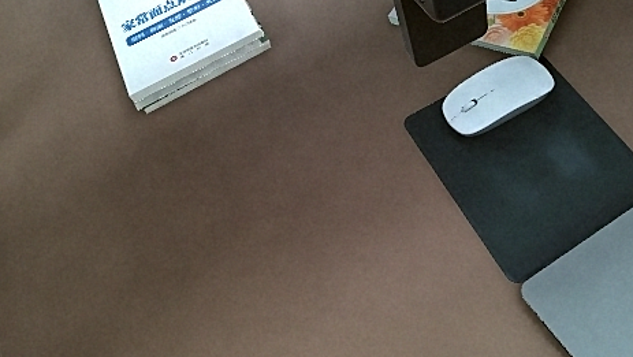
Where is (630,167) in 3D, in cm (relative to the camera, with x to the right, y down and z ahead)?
(28.9, -1.1, 59.8)

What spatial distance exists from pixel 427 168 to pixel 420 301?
13.5 cm

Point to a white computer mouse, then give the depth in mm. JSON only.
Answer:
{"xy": [510, 88], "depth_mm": 637}

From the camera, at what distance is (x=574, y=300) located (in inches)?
21.47

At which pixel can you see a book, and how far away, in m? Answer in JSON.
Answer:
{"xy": [235, 62], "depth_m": 0.766}

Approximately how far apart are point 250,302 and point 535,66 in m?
0.369

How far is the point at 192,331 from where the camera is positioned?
0.631 metres

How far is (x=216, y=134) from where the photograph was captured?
733 millimetres

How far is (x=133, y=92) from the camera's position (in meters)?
0.734

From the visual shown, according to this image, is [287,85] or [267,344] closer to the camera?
[267,344]

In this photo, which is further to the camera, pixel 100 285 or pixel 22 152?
pixel 22 152

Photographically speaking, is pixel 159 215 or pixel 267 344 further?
pixel 159 215

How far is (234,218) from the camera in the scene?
677mm

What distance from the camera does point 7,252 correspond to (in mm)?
728

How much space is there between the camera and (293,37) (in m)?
0.772

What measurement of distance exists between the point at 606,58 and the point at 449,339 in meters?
0.330

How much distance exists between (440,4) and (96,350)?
24.26 inches

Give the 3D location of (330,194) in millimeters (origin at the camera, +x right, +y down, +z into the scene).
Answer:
(14, 16, 663)

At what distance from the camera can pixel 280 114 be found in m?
0.724
